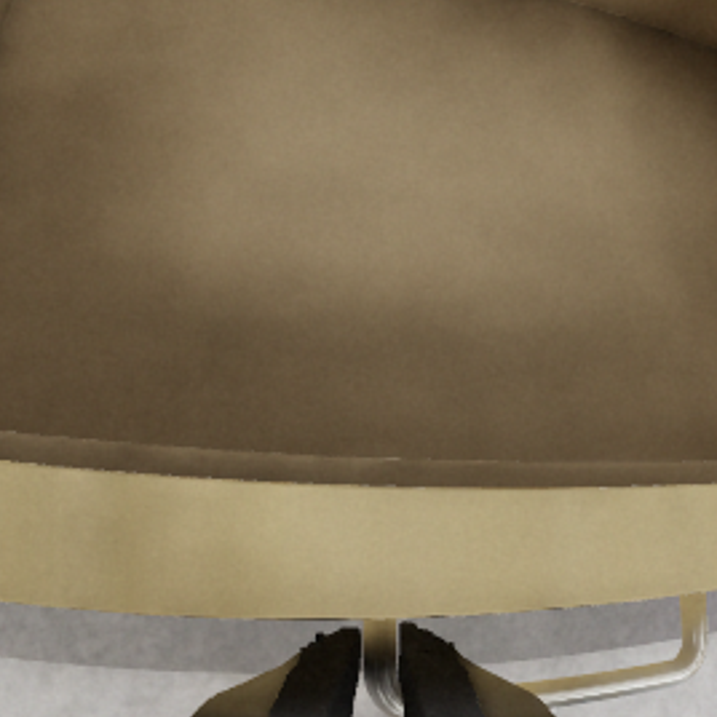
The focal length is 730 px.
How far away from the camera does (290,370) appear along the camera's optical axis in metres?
0.23

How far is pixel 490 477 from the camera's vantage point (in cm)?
13.4

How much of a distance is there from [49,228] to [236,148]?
7.2 centimetres

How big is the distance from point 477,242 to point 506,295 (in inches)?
0.90

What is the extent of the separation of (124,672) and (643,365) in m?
0.74

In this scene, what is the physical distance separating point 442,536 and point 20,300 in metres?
0.17

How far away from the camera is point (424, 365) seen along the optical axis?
24.2 centimetres

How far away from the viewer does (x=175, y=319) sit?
225mm

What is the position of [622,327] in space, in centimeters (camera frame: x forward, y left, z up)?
(26.8, -10.2, 1.1)

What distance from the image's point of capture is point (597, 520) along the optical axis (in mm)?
109

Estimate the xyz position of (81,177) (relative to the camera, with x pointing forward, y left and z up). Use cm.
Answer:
(23.1, 9.5, 6.1)

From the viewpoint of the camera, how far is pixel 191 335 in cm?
22.5

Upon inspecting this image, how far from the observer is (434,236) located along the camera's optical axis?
0.848 feet

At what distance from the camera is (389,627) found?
6.41 inches

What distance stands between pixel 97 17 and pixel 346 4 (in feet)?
0.34

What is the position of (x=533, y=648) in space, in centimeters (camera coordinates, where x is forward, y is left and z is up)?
(90.3, -23.1, -39.1)

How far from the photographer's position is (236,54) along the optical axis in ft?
0.86
